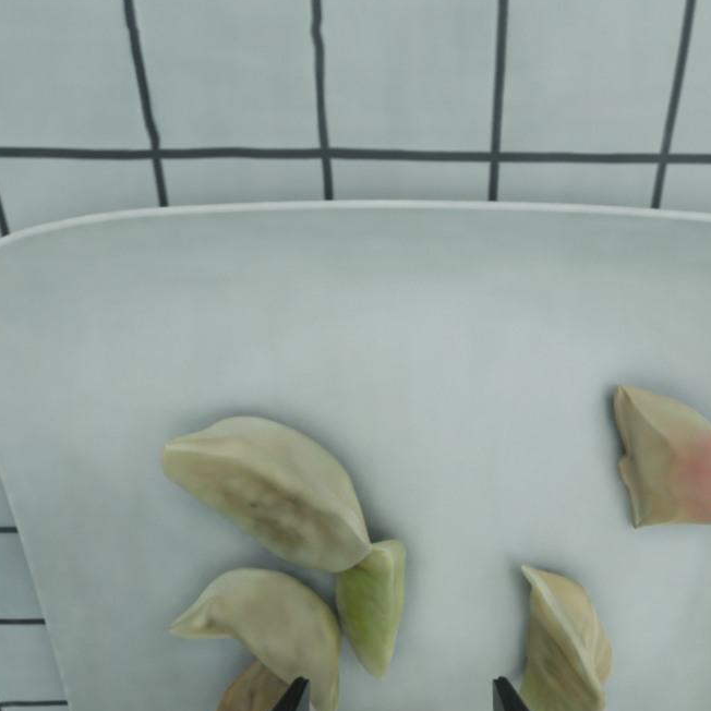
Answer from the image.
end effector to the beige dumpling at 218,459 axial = 10 millimeters.
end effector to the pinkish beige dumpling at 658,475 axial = 25 millimeters.
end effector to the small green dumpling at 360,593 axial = 39 millimeters.
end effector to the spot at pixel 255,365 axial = 28 millimeters.
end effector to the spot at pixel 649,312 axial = 19 millimeters.
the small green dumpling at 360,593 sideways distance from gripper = 13 millimeters to the left.
